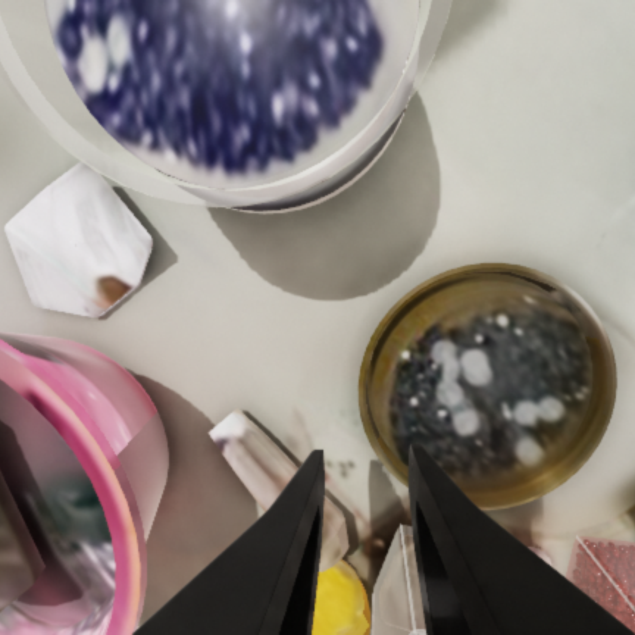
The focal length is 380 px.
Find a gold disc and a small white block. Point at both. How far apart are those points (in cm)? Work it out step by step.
Gold disc: pixel (465, 387), depth: about 16.3 cm
Small white block: pixel (61, 260), depth: about 15.9 cm
Offset across the image: about 18.0 cm
Depth offset = 16.3 - 15.9 = 0.4 cm
Straight-line distance = sqrt(offset across the image^2 + depth offset^2) = sqrt(18.0^2 + 0.4^2) = 18.0 cm
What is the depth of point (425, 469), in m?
0.089
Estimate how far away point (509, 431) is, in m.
0.166
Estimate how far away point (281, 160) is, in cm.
9.7
